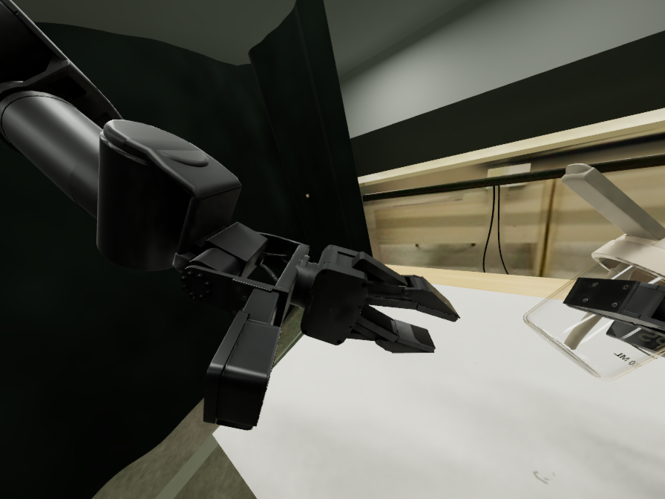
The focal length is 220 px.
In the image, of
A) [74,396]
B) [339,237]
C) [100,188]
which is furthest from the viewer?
[339,237]

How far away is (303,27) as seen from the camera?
3.563 feet

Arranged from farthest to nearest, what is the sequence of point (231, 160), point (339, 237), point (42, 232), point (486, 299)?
point (339, 237) → point (231, 160) → point (42, 232) → point (486, 299)

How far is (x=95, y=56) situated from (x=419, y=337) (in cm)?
140.6

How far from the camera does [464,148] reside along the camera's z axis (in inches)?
52.65

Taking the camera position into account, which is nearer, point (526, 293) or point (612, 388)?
point (612, 388)

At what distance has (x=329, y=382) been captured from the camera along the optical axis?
362mm

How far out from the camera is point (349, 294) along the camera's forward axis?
18.8 centimetres

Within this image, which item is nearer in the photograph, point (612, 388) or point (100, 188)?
point (100, 188)

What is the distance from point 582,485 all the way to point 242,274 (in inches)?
14.82

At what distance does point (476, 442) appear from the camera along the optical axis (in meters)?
0.261

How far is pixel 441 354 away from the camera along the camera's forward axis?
37.3cm

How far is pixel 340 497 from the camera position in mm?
234

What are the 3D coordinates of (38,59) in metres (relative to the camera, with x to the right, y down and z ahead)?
(-0.324, -0.206, 0.220)

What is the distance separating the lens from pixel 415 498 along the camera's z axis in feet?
0.740

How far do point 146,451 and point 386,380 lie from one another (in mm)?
1349

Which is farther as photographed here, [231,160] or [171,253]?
[231,160]

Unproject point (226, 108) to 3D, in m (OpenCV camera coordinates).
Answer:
(-0.651, -0.831, 1.294)

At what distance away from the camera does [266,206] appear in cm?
154.8

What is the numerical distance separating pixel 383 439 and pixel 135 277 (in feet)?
3.750

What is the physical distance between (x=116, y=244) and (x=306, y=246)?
0.572 ft

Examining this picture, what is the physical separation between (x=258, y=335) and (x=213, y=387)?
0.033m

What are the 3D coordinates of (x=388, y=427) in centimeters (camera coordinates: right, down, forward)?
(6.9, 23.7, 28.9)
